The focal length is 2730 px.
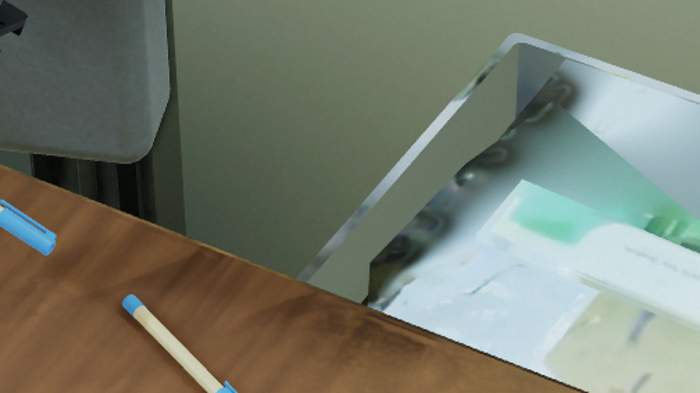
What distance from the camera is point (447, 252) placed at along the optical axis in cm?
176.2

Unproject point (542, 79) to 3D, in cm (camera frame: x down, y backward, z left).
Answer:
(-8.3, -194.1, -13.7)

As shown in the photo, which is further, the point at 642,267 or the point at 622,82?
the point at 622,82

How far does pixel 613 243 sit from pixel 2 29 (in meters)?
0.410

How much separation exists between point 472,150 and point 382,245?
129mm

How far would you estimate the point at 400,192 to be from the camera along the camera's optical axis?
183.2 centimetres

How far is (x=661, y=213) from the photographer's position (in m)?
1.790

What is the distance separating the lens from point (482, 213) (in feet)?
5.875

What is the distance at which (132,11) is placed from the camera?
6.228 feet

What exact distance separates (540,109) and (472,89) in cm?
5.0

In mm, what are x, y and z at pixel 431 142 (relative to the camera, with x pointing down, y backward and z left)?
(-37, -1850, -55)

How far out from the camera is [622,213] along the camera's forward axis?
5.874 feet

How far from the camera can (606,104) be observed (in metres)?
1.878

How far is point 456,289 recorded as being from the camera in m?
1.736

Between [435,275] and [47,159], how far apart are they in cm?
50.6

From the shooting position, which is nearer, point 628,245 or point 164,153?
point 628,245

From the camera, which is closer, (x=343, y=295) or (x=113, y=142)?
(x=343, y=295)
